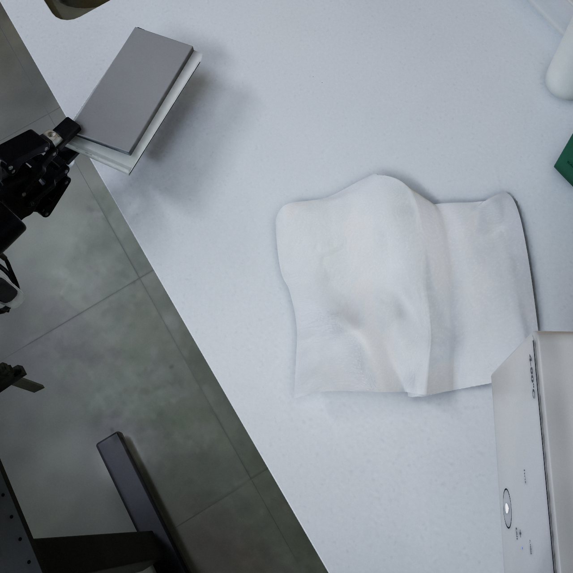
the white cloth at (x=402, y=295) distance to camera:
30 inches.
the grey rectangular panel at (x=150, y=67) z distance from camera:
31 inches.
the surface at (x=206, y=386)/the surface at (x=66, y=166) closer to camera:
The surface at (x=66, y=166).
camera depth of the surface at (x=338, y=548):
27 inches.
further back: the surface at (x=149, y=181) or the surface at (x=314, y=562):
The surface at (x=314, y=562).
the surface at (x=251, y=462) distance to camera:
61 inches.
estimated depth of the surface at (x=310, y=3):
36 inches.
